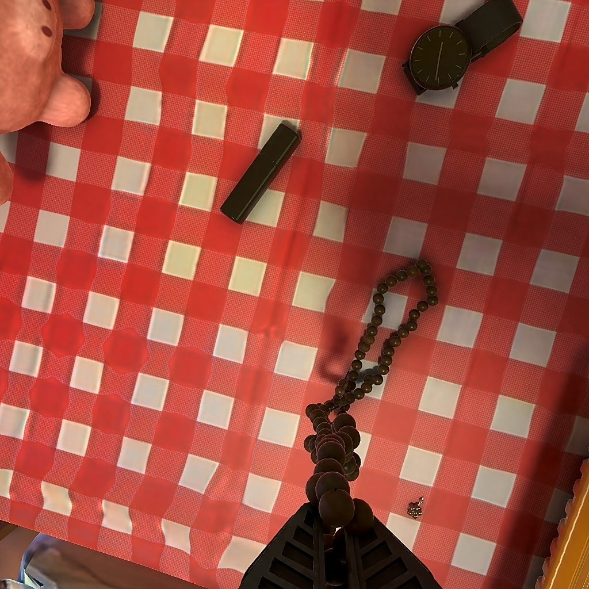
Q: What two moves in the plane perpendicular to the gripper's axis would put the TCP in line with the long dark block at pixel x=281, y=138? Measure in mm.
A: left 18 millimetres; up 79 millimetres
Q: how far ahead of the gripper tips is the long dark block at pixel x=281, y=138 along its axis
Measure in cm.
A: 24.3 centimetres
